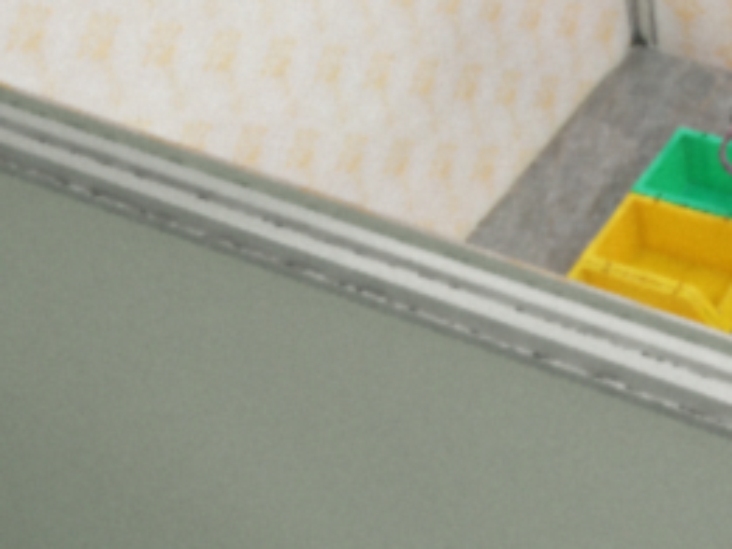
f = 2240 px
> Figure out whether the spot at (x=161, y=480) or the spot at (x=436, y=7) is nearer the camera.
(A) the spot at (x=161, y=480)
(B) the spot at (x=436, y=7)
(A)
> What's the depth of the spot at (x=110, y=511) in this frame?
(A) 0.89m
(B) 0.23m
(C) 1.74m
(D) 0.46m
(C)
> How far does the yellow container seen at (x=705, y=267) lie from the point of view of this shot?
(A) 2.52m
(B) 3.78m
(A)
> Measure how far the yellow container seen at (x=705, y=267) and the spot at (x=430, y=362) are from each other.
(A) 1.23m
(B) 0.65m
(A)
